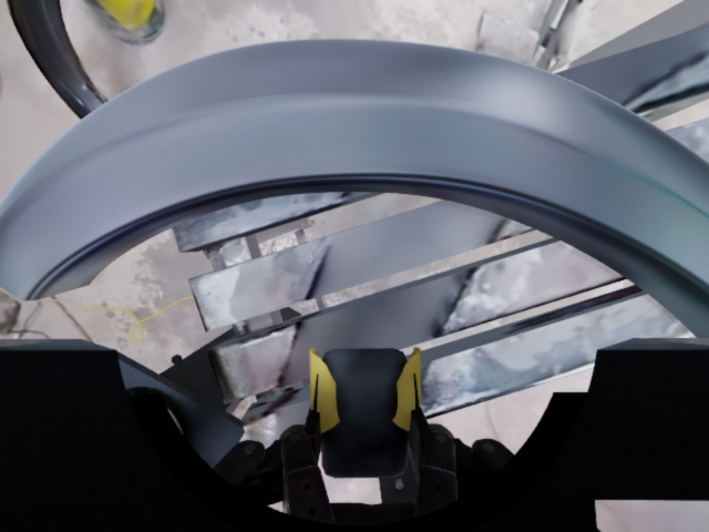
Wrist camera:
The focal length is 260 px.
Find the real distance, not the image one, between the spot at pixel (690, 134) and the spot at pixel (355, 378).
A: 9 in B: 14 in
B: 14 in
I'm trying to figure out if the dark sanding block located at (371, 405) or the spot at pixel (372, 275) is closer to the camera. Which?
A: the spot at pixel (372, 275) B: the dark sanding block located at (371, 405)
B: the dark sanding block located at (371, 405)
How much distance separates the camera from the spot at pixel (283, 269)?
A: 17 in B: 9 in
B: 9 in
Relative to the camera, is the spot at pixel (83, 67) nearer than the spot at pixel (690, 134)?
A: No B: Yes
A: No
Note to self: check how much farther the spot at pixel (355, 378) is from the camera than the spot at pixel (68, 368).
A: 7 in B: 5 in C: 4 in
B: 5 in
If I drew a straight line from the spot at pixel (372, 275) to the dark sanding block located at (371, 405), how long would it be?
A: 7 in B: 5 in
B: 5 in
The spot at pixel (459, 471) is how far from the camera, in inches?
4 in
